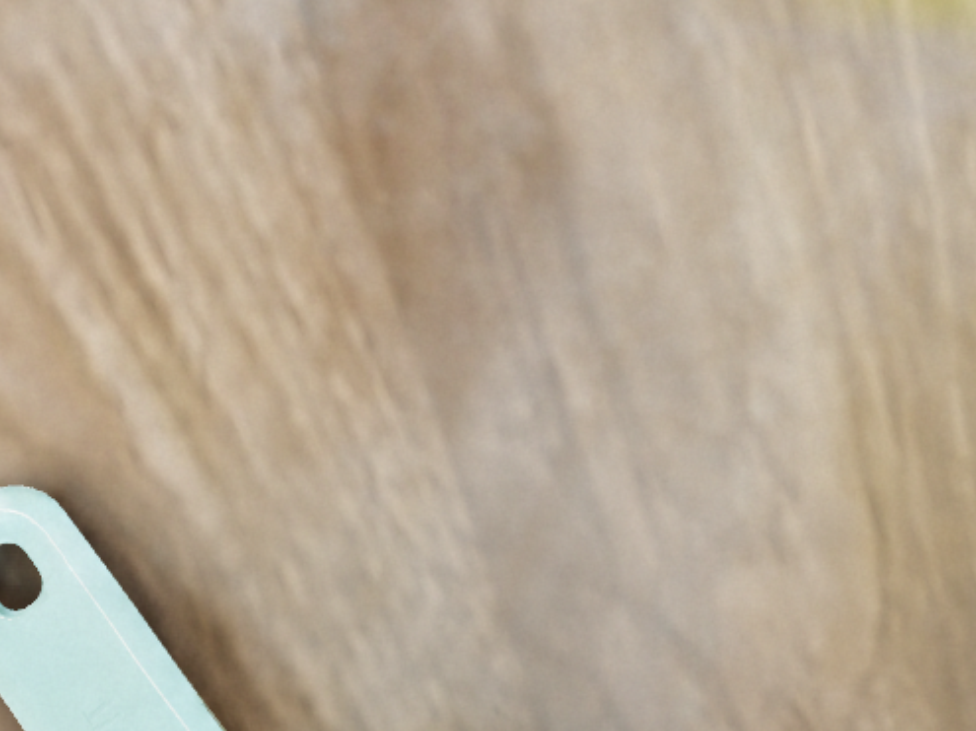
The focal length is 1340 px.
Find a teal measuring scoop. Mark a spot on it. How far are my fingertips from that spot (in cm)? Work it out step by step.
Where the fingertips would meet: at (569, 678), depth: about 8.6 cm
Teal measuring scoop: at (75, 708), depth: about 18.1 cm
Ahead = object depth - fingertip depth = 18.1 - 8.6 = 9.5 cm
Right of the fingertips: about -6.0 cm
Down from the fingertips: about 3.8 cm
Total distance = sqrt(ahead^2 + right^2 + down^2) = sqrt(9.5^2 + (-6.0)^2 + 3.8^2) = 11.9 cm
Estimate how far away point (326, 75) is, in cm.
18.4
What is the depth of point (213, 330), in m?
0.188
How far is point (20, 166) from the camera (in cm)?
18.1
